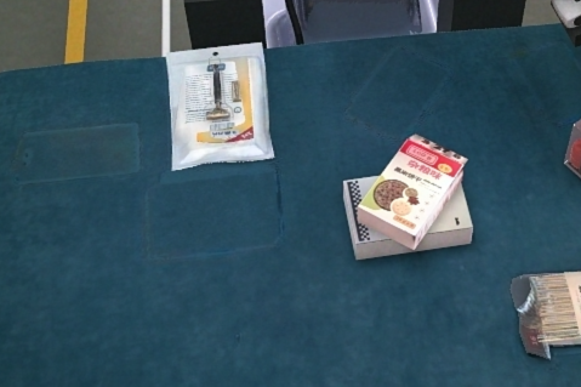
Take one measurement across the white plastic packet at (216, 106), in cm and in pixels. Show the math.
Real size: about 16.5 cm
Edges: (171, 111), (269, 101)
Size in the image = sqrt((269 - 171)^2 + (111 - 101)^2) = 99 px
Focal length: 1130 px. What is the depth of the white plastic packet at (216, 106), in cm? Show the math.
Distance = focal length * real size / size in the image = 1130 * 16.5 / 99 = 188.3 cm
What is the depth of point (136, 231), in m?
1.774
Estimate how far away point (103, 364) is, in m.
1.642
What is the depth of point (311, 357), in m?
1.653
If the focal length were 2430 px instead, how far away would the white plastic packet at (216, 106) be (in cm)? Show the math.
Distance = focal length * real size / size in the image = 2430 * 16.5 / 99 = 405.0 cm
